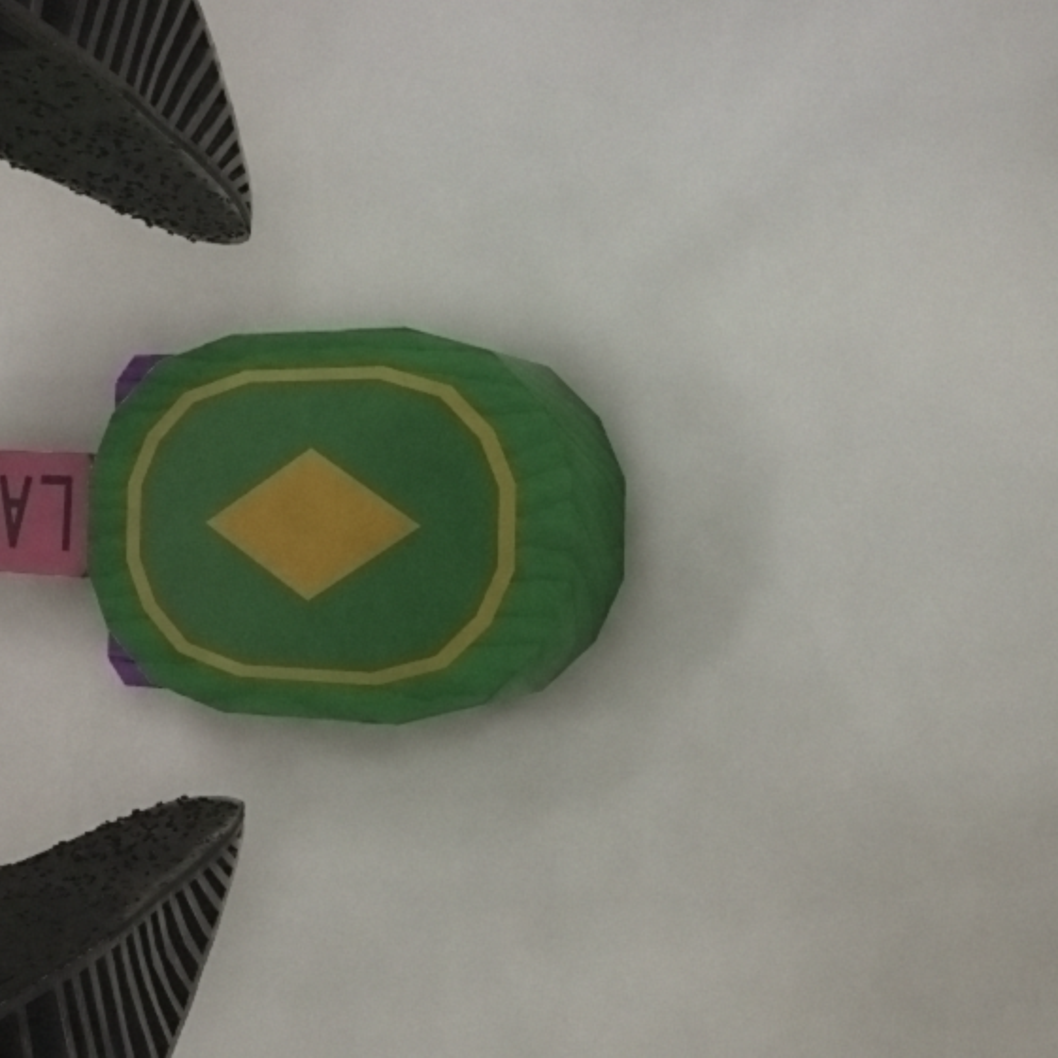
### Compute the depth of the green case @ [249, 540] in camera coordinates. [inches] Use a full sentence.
Looking through the camera, the green case @ [249, 540] is about 8.4 inches away.

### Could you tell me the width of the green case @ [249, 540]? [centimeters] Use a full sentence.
The green case @ [249, 540] measures 6.1 centimeters across.

